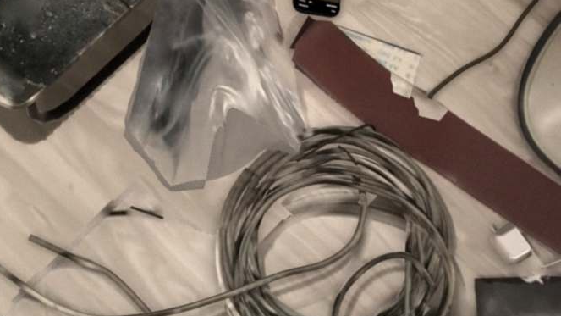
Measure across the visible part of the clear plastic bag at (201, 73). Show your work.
True size ≈ 25.1 cm
Edge pixels: (132, 92), (287, 50)
Size in the image = √((287 − 132)² + (92 − 50)²) = 161 px
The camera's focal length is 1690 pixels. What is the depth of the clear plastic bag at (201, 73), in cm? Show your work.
Depth = focal length × true size / size in the image = 1690 × 25.1 / 161 = 263.5 cm
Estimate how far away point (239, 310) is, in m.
2.484
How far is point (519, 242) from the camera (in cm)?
252.6
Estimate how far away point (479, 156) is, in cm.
261.7
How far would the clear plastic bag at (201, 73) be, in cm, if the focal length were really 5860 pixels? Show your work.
Depth = focal length × true size / size in the image = 5860 × 25.1 / 161 = 913.6 cm
